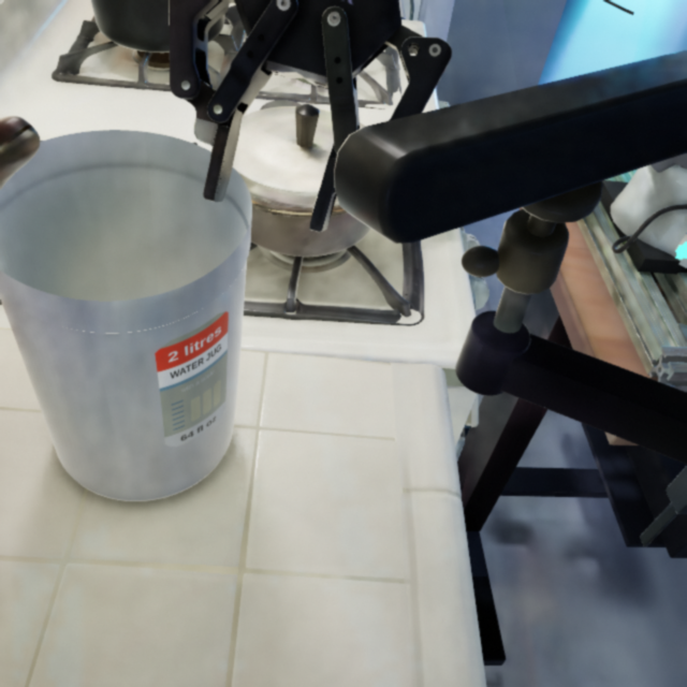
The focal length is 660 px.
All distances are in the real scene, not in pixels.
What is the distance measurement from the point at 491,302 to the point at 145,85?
1397 millimetres

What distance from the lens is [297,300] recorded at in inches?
23.81

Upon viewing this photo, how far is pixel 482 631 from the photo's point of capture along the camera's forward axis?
1229mm

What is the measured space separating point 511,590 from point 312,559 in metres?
1.110

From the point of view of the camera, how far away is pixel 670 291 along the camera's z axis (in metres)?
0.834

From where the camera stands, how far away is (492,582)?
55.67 inches

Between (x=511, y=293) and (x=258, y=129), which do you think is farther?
(x=258, y=129)

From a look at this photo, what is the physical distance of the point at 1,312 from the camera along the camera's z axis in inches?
22.42

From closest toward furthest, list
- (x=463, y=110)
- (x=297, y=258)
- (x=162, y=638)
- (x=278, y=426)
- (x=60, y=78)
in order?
1. (x=463, y=110)
2. (x=162, y=638)
3. (x=278, y=426)
4. (x=297, y=258)
5. (x=60, y=78)

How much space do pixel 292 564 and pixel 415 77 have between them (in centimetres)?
30.3

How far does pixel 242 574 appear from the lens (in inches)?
16.67

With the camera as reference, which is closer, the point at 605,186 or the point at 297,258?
the point at 297,258

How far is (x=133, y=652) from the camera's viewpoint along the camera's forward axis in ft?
1.260

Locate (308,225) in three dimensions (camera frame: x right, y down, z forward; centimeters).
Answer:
(-3.1, -10.3, 58.1)

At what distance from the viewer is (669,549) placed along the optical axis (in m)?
1.267

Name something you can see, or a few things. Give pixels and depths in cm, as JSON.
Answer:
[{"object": "burner grate", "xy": [340, 313], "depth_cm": 59.8}]

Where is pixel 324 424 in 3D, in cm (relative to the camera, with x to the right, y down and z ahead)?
(-1.5, 6.3, 51.3)

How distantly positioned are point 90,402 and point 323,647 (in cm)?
20.1
